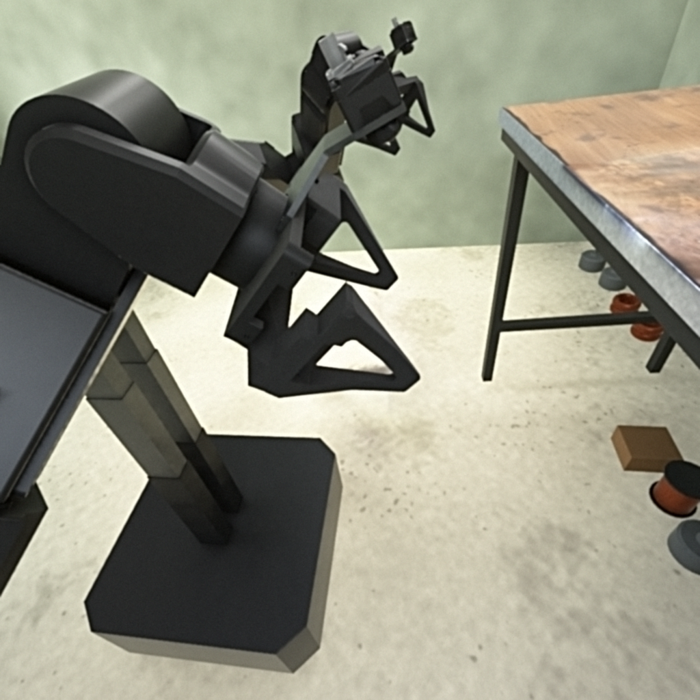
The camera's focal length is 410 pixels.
1. Please tell me the depth of point (x=227, y=614) as seen from the camera. I need it in cm. Number only.
101.1
2. For this image, determine the depth of point (x=294, y=266). I need it in cm. Number only.
17.8
3. At what distance from the camera does point (x=366, y=46) appear, in cm? Number only.
63.2
4. Which sits in front relative to the camera, point (x=243, y=543) or point (x=568, y=183)?
point (x=568, y=183)
5. Point (x=145, y=514) is how far from the camera, in cm? Number only.
123.8
6. How far is point (x=245, y=549) from where the picture was taken, in cm? Number only.
112.7
